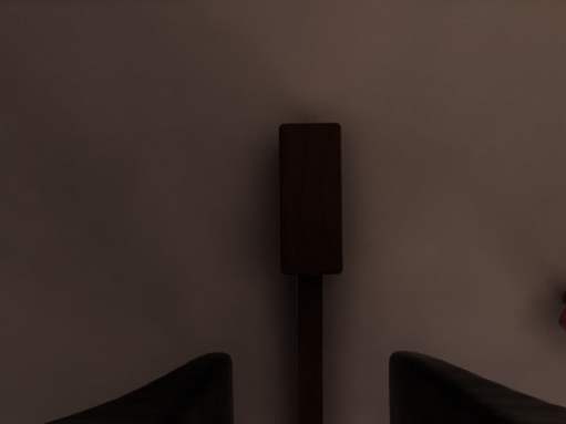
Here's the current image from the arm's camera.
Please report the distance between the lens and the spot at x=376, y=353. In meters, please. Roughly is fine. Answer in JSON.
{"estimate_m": 0.11}
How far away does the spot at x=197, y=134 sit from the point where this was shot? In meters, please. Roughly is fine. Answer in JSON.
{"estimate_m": 0.11}
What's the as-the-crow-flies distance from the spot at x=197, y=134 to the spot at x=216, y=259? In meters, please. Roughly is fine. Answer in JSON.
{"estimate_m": 0.03}
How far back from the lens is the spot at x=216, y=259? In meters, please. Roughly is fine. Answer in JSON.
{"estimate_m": 0.11}
